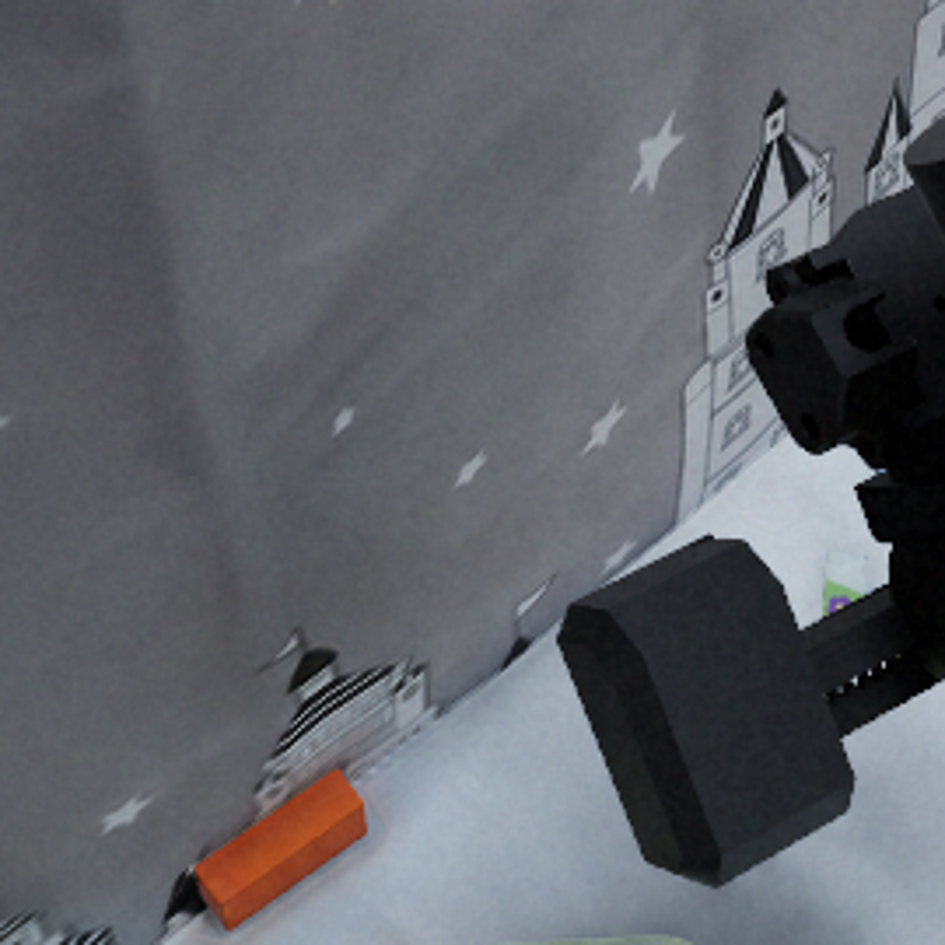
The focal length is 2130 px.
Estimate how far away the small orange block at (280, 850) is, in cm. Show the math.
Actual size ≈ 5.9 cm
Opposite edges: (207, 902), (360, 795)
Apparent size = √((360 − 207)² + (902 − 795)²) = 187 px
Distance = focal length × actual size / apparent size = 2130 × 5.9 / 187 = 67.2 cm
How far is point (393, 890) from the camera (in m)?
0.720
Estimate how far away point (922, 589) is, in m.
0.433
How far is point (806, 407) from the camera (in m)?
0.410
